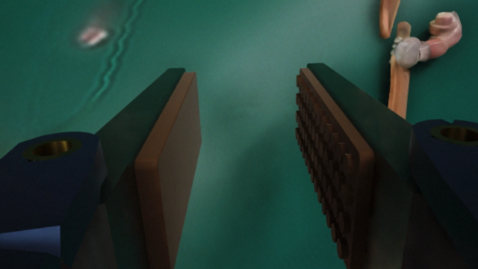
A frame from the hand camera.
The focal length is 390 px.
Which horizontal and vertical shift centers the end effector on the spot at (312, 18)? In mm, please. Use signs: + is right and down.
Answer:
[+24, -19]
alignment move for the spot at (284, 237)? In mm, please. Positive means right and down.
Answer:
[+13, +50]
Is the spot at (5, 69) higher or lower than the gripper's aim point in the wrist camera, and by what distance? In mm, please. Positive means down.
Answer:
-2
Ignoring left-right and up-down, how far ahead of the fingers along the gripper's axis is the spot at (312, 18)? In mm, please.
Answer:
46
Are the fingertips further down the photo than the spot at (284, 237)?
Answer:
no
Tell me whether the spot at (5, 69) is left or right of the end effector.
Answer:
left
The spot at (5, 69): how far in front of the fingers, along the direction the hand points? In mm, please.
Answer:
36
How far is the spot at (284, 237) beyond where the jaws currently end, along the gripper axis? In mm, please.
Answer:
11
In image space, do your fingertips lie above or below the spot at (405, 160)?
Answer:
above
